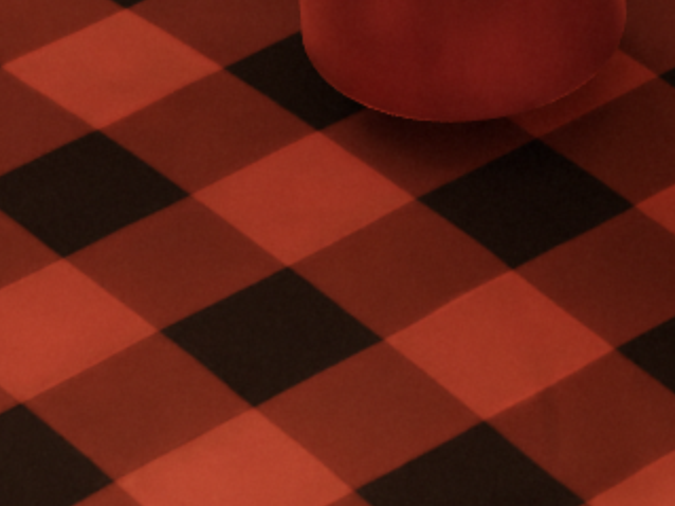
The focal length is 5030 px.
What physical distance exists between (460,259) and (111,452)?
10.9cm

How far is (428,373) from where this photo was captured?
3.977 feet

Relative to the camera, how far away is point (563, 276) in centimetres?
124.1

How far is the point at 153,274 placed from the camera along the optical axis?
4.106 feet

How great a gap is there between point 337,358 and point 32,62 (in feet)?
0.52

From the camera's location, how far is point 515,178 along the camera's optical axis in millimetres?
1275

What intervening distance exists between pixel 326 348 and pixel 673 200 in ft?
0.34

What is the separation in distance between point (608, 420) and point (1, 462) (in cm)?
14.4

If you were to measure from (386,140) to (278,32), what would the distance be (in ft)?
0.20

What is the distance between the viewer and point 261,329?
48.45 inches

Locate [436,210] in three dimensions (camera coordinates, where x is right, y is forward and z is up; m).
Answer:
(0.025, 1.265, 0.011)

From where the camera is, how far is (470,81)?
49.59 inches

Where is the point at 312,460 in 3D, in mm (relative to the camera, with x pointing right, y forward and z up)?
(-6, 1188, -49)

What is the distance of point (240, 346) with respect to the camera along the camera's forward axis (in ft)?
4.02

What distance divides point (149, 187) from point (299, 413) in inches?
4.08

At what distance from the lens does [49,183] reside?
1285mm

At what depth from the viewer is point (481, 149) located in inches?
50.65

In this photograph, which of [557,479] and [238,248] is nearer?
[557,479]

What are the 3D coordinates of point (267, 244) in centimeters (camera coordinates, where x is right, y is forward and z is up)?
(-1.7, 125.9, 0.2)
